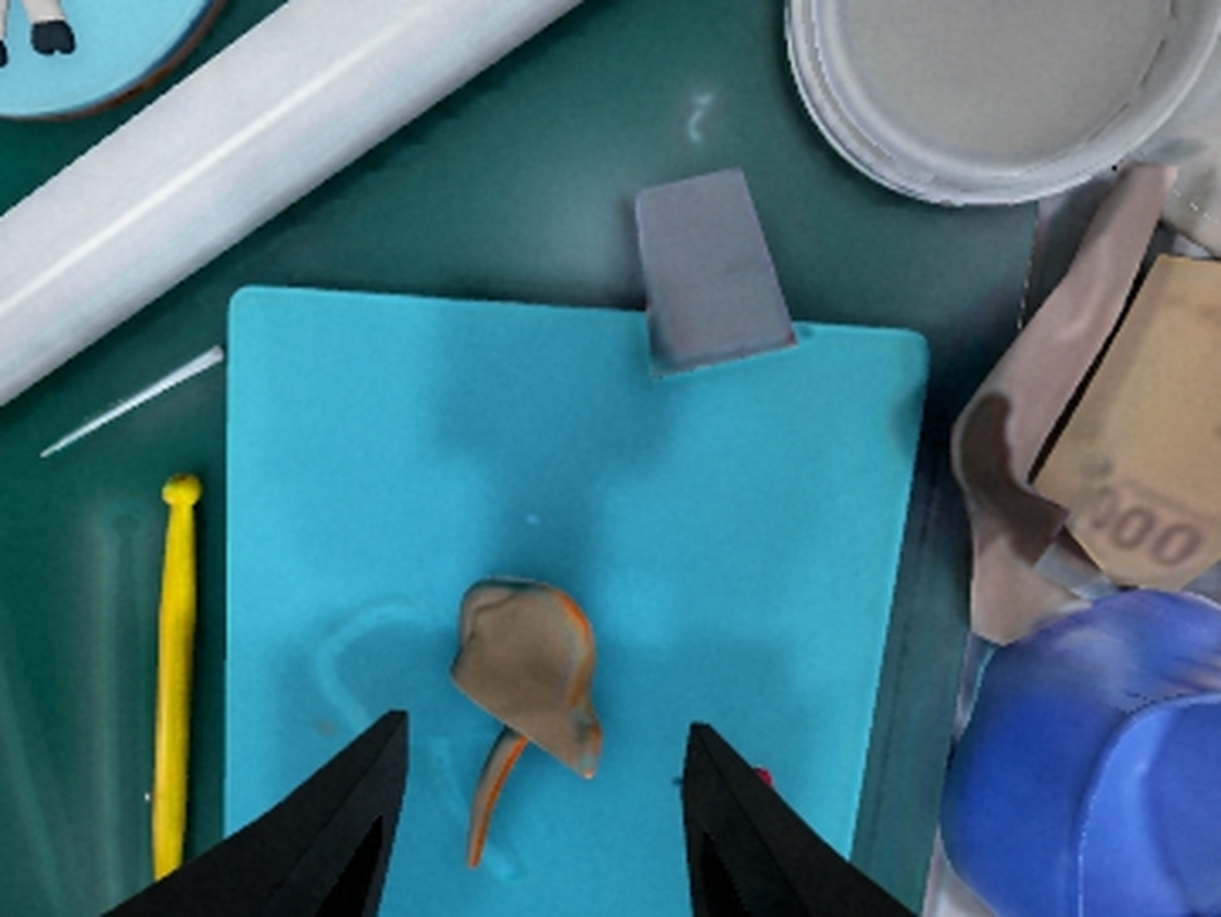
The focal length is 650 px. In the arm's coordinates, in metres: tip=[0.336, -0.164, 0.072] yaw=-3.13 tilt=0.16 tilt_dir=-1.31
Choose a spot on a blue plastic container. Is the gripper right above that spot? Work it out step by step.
Blue plastic container: at (1219, 915)
Where the gripper would land: (552, 689)
Offset right in the image ≈ 0.143 m
Offset up in the image ≈ -0.047 m
Image right, in the arm's axes = (cos(yaw), sin(yaw)) = (cos(-3.13), sin(-3.13)) = (-1.000, -0.012)
Image up, in the arm's axes = (-sin(yaw), cos(yaw)) = (0.012, -1.000)
Move = offset right · image right + offset up · image up = 0.143 · (-1.000, -0.012) + (-0.047) · (0.012, -1.000) = (-0.144, 0.045) m
New position = tip + move = (0.336, -0.164) + (-0.144, 0.045) = (0.192, -0.119) m
Distance to move = √((-0.144)² + 0.045²) = 0.151 m
Lined up (within 0.02 m)? 0.151 ≥ 0.02, so no
